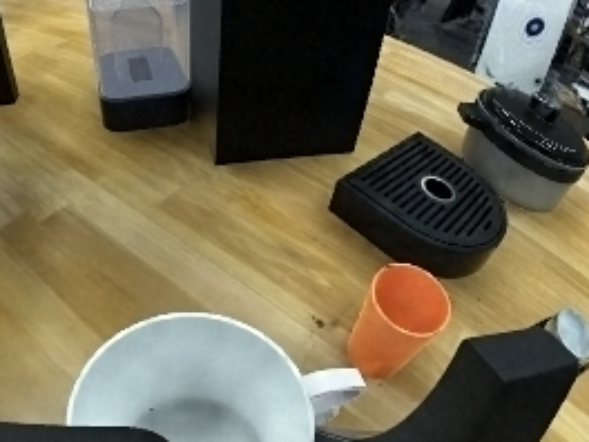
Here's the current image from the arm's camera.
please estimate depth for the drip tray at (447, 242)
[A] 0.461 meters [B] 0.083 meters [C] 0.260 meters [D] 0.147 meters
[C]
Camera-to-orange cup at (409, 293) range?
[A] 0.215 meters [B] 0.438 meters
[A]
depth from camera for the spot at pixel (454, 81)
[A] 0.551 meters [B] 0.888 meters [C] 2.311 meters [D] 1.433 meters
[A]
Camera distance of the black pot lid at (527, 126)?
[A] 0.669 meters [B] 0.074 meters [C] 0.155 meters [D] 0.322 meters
[D]
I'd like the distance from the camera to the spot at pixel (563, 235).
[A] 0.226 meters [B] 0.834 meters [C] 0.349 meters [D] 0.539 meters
[C]
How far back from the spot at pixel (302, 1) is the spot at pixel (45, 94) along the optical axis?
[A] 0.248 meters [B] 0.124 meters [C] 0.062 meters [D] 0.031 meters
[B]
